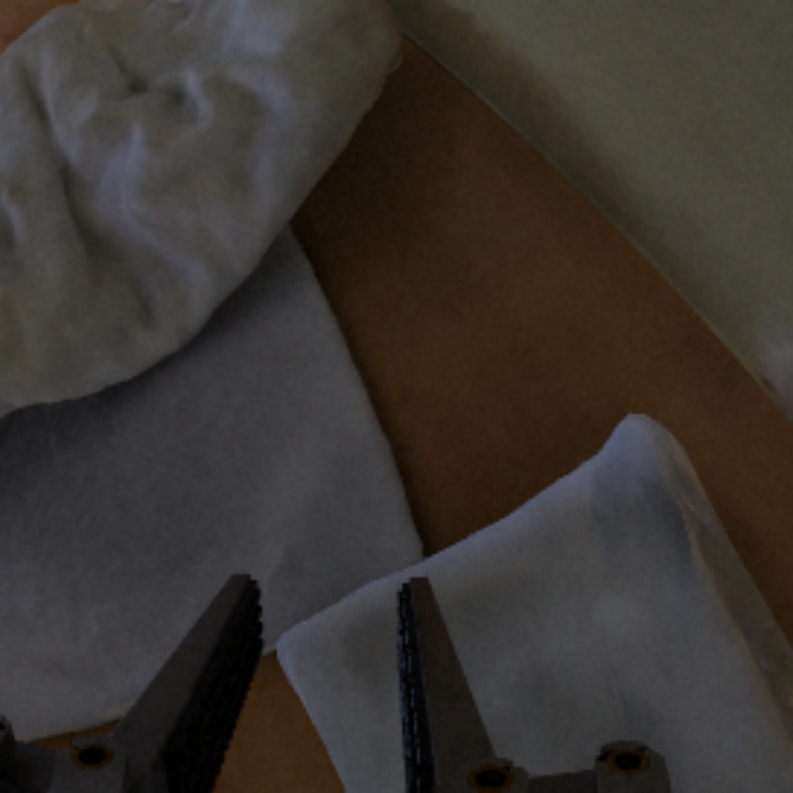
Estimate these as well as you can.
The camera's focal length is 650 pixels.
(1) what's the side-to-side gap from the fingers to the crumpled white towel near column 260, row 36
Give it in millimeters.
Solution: 57 millimeters to the left
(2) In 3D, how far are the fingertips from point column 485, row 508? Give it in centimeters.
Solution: approx. 15.3 centimeters
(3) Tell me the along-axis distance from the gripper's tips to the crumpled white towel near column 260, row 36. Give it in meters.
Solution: approx. 0.203 meters
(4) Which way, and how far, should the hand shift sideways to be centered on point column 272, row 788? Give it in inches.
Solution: 1.5 inches to the left
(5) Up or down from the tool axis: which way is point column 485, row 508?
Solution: down
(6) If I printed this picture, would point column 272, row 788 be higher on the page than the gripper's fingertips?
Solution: no
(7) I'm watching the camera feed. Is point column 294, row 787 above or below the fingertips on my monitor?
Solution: below
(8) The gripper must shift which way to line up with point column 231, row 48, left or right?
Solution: left
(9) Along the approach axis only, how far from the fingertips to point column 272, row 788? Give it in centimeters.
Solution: approx. 10.7 centimeters
